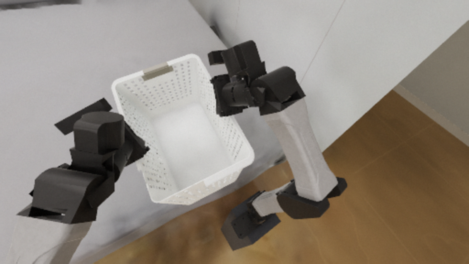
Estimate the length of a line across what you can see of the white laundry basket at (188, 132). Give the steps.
Real span ≈ 40.4 cm
Edge pixels: (152, 67), (210, 193)
Apparent span = sqrt((210 - 152)^2 + (193 - 67)^2) = 139 px
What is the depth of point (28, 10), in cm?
125.0
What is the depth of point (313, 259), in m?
1.20
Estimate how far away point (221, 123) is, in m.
0.62
